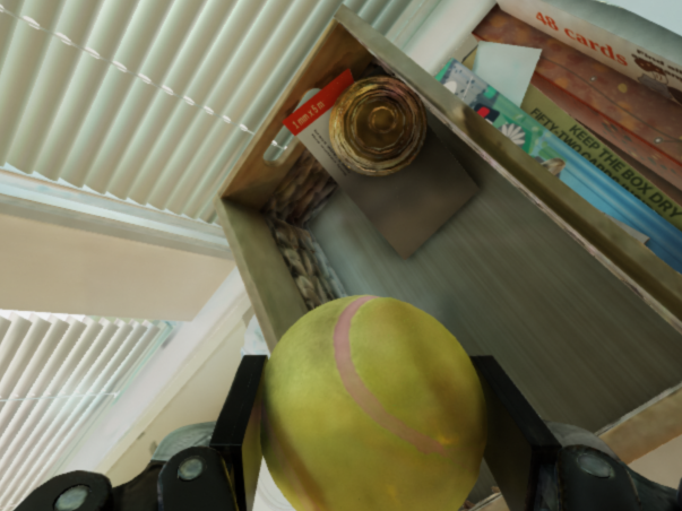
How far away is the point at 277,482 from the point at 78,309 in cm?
44.2

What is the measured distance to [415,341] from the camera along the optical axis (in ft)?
0.314

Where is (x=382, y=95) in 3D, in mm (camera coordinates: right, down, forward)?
(30, -116, 281)

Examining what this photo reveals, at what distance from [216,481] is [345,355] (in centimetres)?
3.6

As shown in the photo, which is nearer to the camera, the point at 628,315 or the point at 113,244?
the point at 628,315

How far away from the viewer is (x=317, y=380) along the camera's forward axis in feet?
0.297

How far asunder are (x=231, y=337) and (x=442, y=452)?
23.45 inches

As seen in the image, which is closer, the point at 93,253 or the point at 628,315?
the point at 628,315

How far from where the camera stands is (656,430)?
0.133m

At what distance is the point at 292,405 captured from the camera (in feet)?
0.300

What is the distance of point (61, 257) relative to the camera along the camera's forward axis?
0.378m

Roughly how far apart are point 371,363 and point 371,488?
0.025 meters

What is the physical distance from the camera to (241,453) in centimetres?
8.1

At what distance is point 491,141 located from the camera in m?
0.187

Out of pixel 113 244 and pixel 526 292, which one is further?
pixel 113 244

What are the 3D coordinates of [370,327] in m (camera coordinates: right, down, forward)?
(0.007, 0.017, 0.097)

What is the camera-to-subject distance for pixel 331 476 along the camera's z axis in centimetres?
8.6
